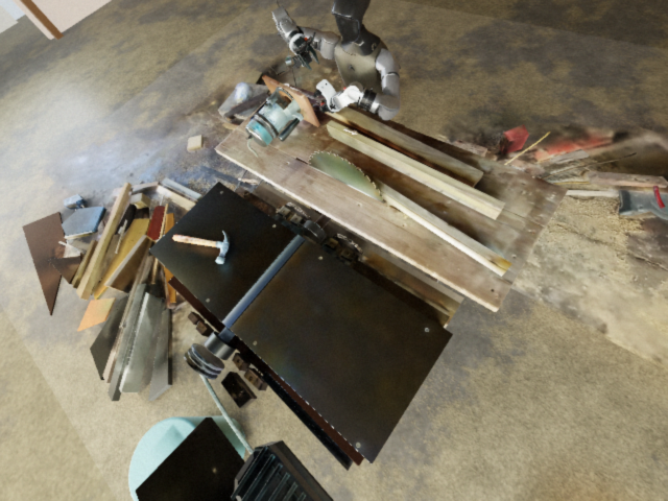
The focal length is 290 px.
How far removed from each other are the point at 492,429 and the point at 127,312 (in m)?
2.19

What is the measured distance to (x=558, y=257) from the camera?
1719 mm

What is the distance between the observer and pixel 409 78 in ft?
8.63

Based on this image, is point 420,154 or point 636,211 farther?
point 636,211

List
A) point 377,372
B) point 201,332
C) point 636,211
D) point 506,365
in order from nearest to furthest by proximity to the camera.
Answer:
point 377,372 < point 201,332 < point 506,365 < point 636,211

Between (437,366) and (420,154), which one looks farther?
(437,366)

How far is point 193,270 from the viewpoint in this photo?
1.11 m

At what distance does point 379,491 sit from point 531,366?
3.159 ft

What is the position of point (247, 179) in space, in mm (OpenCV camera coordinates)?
(-704, -584, 2409)

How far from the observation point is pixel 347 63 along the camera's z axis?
1178 millimetres

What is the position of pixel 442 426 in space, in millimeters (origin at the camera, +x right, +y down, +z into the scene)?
(531, 864, 1449)

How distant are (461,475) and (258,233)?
142.4cm

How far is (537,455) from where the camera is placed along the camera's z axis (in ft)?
4.40

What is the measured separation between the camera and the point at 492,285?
0.88 metres

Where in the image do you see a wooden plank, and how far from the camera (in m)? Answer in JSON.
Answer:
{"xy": [438, 161], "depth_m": 1.072}

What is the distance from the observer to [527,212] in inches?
37.79

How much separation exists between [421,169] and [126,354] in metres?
1.92

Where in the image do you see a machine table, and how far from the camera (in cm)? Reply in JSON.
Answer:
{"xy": [225, 286], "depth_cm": 105.6}

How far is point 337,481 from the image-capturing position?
1419mm
